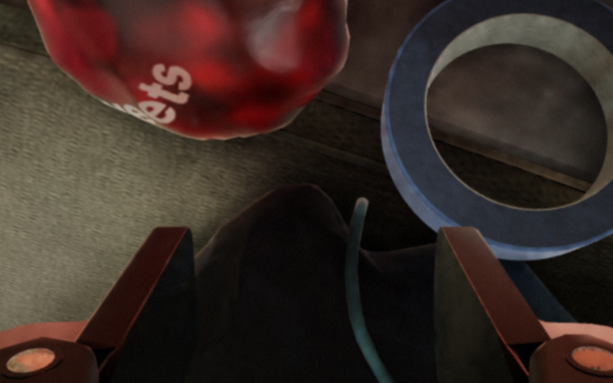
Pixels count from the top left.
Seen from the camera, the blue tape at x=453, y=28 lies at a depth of 0.247 m.
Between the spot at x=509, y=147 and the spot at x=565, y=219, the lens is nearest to the spot at x=565, y=219.
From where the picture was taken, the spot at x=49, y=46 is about 0.240 m away.
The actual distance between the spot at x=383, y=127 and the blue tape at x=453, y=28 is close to 0.046 m.
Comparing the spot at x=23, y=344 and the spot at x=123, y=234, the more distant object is the spot at x=123, y=234.
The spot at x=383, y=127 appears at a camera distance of 0.248 m.
